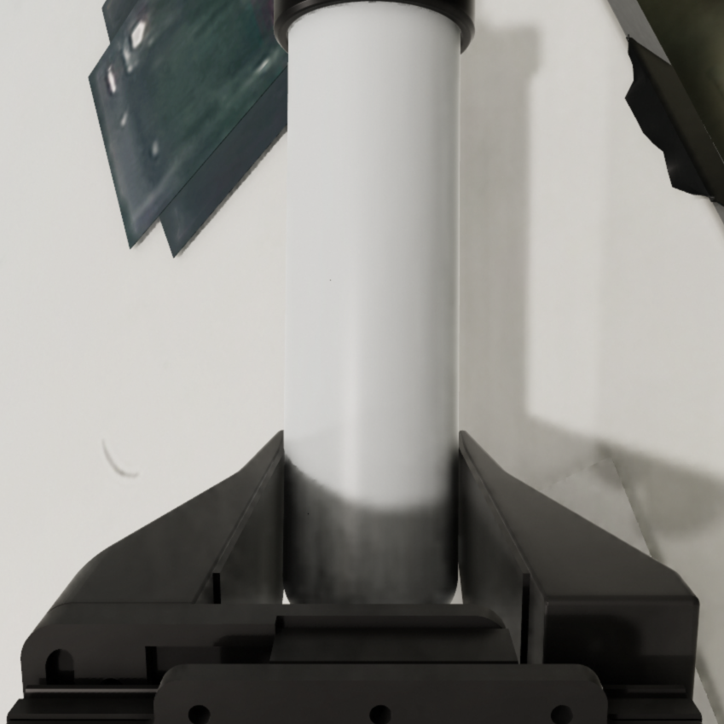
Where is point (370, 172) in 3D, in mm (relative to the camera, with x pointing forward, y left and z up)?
(162, -2, 36)

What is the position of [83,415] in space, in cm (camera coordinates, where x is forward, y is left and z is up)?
(39.3, 12.7, -2.4)

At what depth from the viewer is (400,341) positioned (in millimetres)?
162

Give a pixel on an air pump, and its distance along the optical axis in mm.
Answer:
(386, 379), 161 mm

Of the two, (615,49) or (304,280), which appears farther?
(615,49)

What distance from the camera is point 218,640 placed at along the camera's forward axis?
0.106 meters

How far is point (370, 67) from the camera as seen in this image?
0.534 ft

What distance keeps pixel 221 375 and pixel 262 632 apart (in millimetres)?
216

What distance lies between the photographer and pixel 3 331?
469 millimetres

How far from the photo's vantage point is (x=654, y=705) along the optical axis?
10.1 cm

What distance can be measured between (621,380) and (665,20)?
954 mm

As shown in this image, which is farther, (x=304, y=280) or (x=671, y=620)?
(x=304, y=280)

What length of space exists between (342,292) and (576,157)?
8.4 cm

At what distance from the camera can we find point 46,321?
43.0 centimetres

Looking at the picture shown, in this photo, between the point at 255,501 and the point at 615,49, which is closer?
the point at 255,501

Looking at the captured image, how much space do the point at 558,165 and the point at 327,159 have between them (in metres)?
0.076

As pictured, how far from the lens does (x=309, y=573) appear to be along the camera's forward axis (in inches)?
6.46

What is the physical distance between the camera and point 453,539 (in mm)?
170
